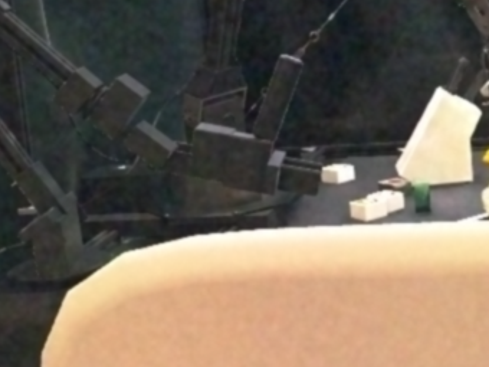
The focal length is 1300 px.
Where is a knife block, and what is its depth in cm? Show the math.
Position in the image: (442, 140)
Opposite edges: (414, 130), (471, 161)
Apparent size = √((471 − 414)² + (161 − 130)²) = 65 px
Real size ≈ 10.0 cm
Depth = focal length × real size ÷ apparent size = 1300 × 10.0 ÷ 65 = 200.0 cm
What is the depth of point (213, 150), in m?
1.23
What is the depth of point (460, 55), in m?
2.12
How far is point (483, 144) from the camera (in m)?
2.12
